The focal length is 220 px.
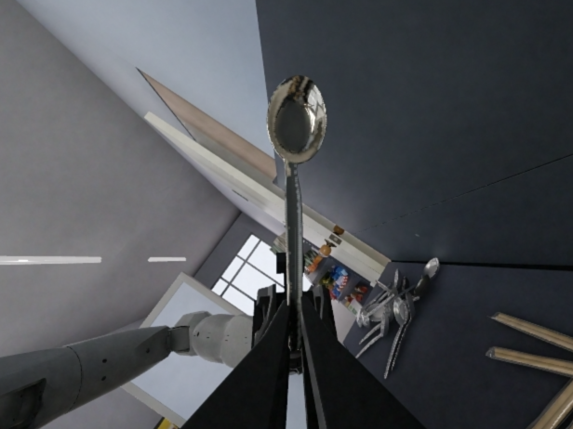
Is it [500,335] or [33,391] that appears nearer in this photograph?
[500,335]

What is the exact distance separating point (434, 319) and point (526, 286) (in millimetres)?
157

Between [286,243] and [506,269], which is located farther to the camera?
[506,269]

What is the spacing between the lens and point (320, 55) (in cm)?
22.5

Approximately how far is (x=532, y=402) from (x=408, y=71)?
0.354m

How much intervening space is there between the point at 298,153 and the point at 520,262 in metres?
0.390

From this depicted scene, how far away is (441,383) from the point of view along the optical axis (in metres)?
0.301

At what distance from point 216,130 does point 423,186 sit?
964 millimetres

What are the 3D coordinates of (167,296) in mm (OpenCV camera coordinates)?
(-890, 633, 1722)

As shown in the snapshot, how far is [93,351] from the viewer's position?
1.436ft

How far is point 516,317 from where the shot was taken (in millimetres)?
263

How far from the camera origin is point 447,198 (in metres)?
0.283

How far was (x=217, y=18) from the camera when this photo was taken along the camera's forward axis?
41.6cm

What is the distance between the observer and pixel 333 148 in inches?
13.84

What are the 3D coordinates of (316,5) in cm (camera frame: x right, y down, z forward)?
(2.7, -17.4, 18.7)

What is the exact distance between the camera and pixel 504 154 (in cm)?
18.8

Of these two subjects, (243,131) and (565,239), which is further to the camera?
(243,131)
